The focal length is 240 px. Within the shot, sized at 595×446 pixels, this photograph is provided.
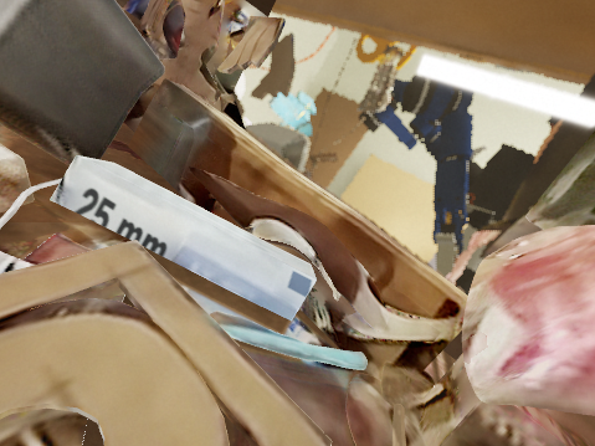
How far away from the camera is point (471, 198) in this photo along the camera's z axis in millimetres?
152

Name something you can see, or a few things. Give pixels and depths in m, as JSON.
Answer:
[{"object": "white box", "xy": [106, 186], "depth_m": 0.108}, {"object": "flat brown oval ring", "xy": [113, 347], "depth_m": 0.071}, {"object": "light blue strip", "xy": [277, 341], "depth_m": 0.112}]

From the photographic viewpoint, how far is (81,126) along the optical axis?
145 millimetres

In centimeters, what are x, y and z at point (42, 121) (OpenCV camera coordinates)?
(-14.0, -5.6, 13.3)

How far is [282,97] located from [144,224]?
171 millimetres

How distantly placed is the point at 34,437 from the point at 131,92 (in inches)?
6.79

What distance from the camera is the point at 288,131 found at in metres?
0.217

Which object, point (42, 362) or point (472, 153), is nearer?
point (42, 362)

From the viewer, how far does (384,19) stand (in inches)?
7.20

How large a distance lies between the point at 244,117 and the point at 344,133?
0.109 m

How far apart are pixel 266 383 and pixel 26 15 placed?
0.651ft

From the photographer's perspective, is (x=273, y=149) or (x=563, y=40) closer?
(x=563, y=40)

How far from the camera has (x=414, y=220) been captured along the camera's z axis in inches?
6.56

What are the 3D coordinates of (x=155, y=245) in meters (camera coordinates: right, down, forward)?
(-0.063, 0.010, 0.108)

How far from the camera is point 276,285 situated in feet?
0.364

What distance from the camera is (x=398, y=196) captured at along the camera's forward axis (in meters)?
0.172

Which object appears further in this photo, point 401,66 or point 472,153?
point 401,66

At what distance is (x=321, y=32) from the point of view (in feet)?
0.678
